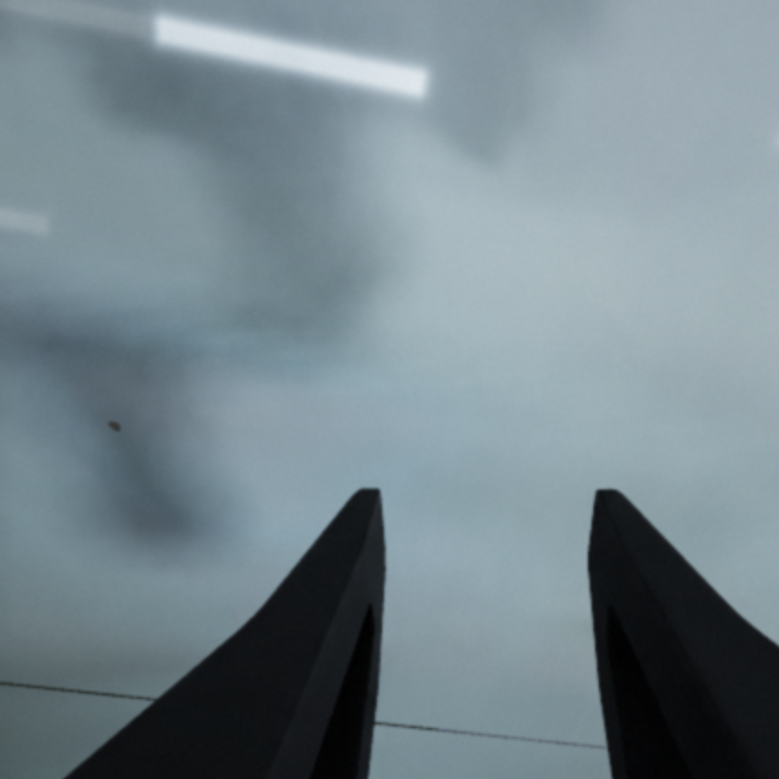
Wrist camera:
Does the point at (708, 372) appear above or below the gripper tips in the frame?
above
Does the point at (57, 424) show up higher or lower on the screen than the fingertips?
higher
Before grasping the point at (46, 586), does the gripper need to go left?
yes
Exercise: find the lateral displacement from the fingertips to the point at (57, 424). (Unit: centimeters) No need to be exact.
10 cm to the left
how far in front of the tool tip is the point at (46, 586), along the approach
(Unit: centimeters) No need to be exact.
8 cm
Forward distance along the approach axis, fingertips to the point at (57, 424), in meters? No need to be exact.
0.07 m
